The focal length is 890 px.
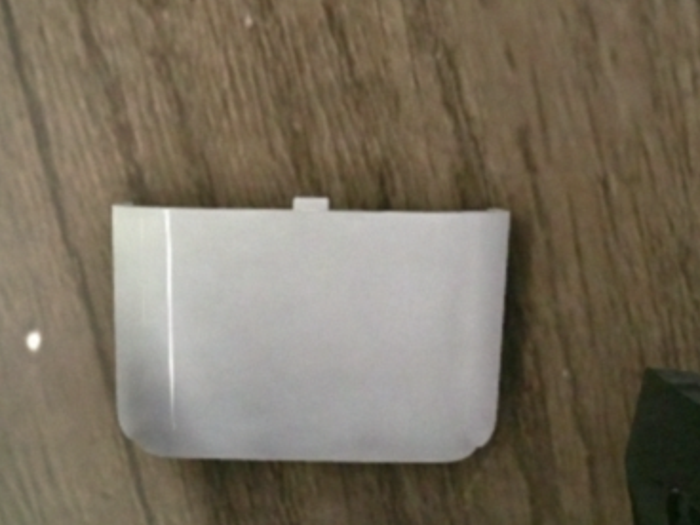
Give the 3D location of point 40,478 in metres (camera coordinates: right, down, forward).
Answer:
(-0.048, 0.033, 0.132)

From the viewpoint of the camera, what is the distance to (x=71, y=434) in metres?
0.132

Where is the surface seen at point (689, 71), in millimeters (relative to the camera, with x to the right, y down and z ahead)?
(47, -26, 131)

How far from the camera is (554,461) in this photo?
0.447ft

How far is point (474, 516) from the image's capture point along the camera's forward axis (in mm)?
137

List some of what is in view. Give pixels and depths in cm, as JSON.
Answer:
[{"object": "white battery cover", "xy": [229, 337], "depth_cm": 11.7}]

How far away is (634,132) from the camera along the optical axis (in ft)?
0.430

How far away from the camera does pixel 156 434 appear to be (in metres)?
0.120

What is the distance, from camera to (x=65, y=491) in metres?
0.133

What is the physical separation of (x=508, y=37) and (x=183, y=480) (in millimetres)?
80

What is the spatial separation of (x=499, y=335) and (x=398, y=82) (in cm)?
3.8

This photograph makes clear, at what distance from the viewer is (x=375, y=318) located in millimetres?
118

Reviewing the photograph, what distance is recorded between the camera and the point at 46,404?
13.1 cm

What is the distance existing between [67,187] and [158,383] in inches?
1.28

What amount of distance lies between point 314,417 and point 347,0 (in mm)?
58
